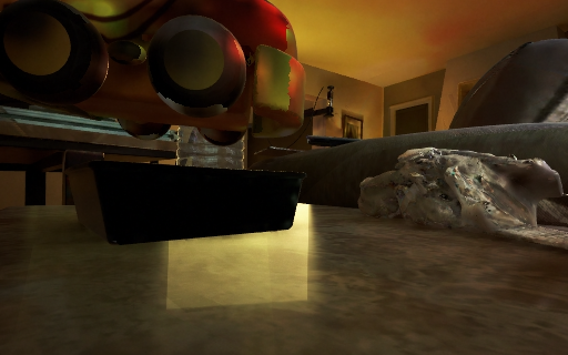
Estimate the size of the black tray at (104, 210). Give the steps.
Actual size ~ 17.9 cm
Edge pixels: (74, 203), (297, 203)
Apparent size = 297 - 74 = 223 px
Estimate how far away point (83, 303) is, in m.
0.102
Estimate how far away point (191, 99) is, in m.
0.092
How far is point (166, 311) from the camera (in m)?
0.097
